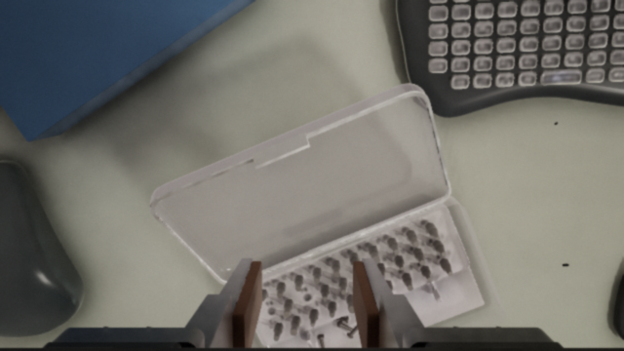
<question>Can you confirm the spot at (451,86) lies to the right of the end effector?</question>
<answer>yes</answer>
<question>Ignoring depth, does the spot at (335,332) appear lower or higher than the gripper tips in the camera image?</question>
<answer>lower</answer>
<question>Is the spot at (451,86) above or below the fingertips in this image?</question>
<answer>above</answer>
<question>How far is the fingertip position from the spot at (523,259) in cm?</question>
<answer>14.6cm</answer>
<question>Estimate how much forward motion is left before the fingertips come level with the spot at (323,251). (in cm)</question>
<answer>7.5cm</answer>
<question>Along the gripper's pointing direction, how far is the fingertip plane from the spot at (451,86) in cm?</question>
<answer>7.5cm</answer>
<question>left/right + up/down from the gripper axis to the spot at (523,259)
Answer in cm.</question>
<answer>right: 11.0cm; down: 2.0cm</answer>
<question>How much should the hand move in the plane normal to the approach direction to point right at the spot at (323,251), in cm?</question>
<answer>right: 0.7cm; down: 1.1cm</answer>
